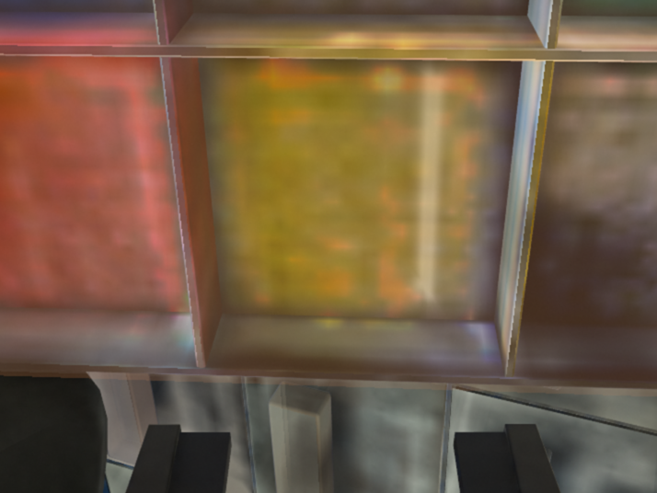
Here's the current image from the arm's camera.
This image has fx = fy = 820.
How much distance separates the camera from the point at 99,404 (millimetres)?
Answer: 156 mm
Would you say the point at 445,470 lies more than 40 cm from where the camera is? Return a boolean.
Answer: False
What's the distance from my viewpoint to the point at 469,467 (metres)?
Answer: 0.117 m
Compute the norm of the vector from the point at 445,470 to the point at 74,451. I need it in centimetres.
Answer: 9.3 cm
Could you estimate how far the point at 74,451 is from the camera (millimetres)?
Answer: 145 mm
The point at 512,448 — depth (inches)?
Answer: 4.7 in
